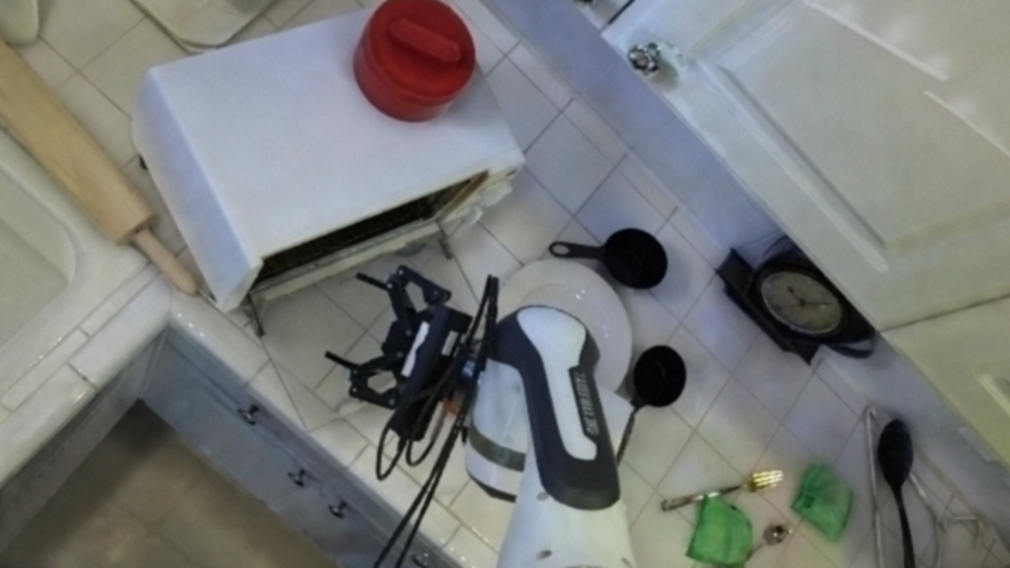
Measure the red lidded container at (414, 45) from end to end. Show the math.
Real span ≈ 13.2 cm
Endpoints: (386, 114), (442, 3)
Apparent span = √((442 - 386)² + (114 - 3)²) = 124 px
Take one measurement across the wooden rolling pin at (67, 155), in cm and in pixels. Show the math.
Real span ≈ 5.7 cm
Endpoints: (50, 172), (89, 137)
Apparent span = √((89 - 50)² + (172 - 137)²) = 52 px
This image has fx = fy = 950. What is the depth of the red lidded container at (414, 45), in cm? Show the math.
Distance = focal length × real span / apparent span = 950 × 13.2 / 124 = 101.1 cm
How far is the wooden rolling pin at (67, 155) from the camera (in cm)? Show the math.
Distance = focal length × real span / apparent span = 950 × 5.7 / 52 = 104.1 cm
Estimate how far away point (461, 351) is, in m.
0.905
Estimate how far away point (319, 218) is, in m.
0.985
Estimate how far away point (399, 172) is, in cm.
103.1
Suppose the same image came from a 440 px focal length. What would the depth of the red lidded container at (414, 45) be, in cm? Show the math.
Distance = focal length × real span / apparent span = 440 × 13.2 / 124 = 46.8 cm
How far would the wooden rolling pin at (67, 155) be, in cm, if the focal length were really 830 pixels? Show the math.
Distance = focal length × real span / apparent span = 830 × 5.7 / 52 = 91.0 cm
